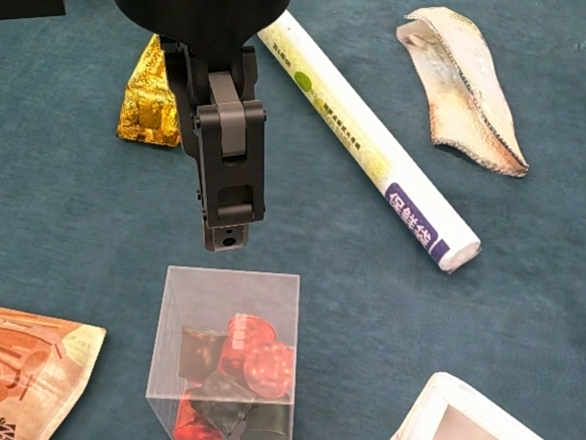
- Calculate the distance from the clear box seen at (244, 319) to point (92, 381).
- approximately 15.5 cm
- is point (396, 386) more distant from the lens than the clear box seen at (244, 319)
Reply YES or NO.
- YES
- Need depth of point (100, 342) from the camera.
- approximately 46.8 cm
- what depth is point (138, 434) at
- approximately 44.7 cm
- What depth would a depth sensor at the camera report for point (568, 383)?
- approximately 49.4 cm
- Tell me if point (522, 296) is beyond 86 cm from the camera. Reply YES or NO.
- NO
